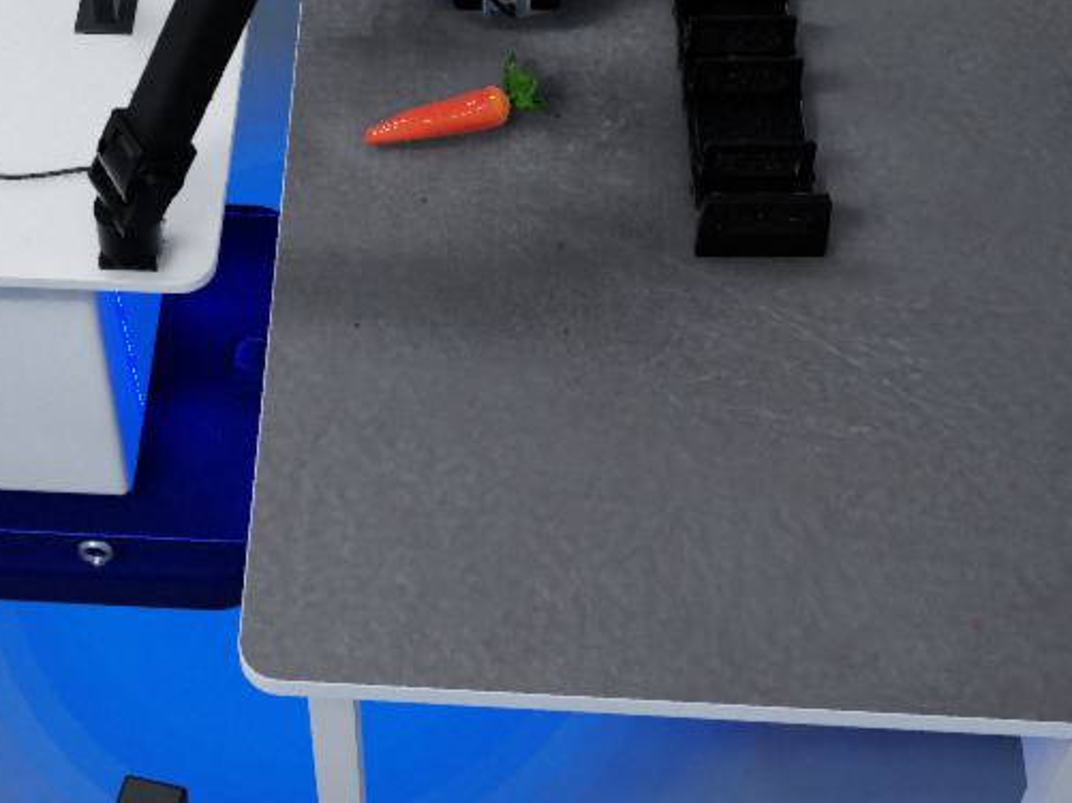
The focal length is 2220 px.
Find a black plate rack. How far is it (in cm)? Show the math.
Location: (752, 140)
Endpoints: (680, 83), (802, 70)
Apparent size = sqrt((802 - 680)**2 + (83 - 70)**2) = 123 px
Real size ~ 11.9 cm
Depth = focal length * real size / apparent size = 2220 * 11.9 / 123 = 214.8 cm
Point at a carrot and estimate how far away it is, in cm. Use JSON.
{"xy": [450, 120], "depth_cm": 212.6}
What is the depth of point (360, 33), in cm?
224.5
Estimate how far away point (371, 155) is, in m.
2.14
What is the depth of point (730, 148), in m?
2.03
